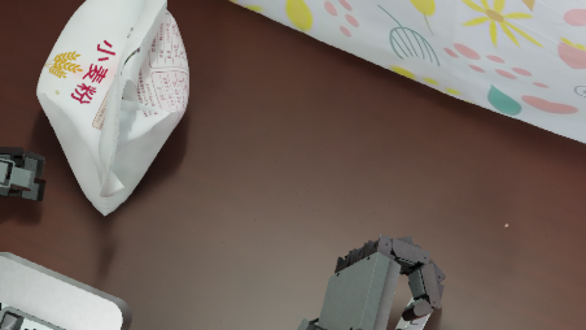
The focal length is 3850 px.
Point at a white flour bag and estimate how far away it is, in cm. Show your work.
Position in the image: (121, 103)
Endpoints: (66, 158), (167, 5)
Apparent size = sqrt((167 - 66)^2 + (158 - 5)^2) = 183 px
Physical size: about 22.6 cm
Distance from the camera = focal length * physical size / apparent size = 3850 * 22.6 / 183 = 475.5 cm
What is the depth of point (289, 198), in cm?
457.4
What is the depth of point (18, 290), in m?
3.728
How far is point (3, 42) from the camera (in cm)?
463.4
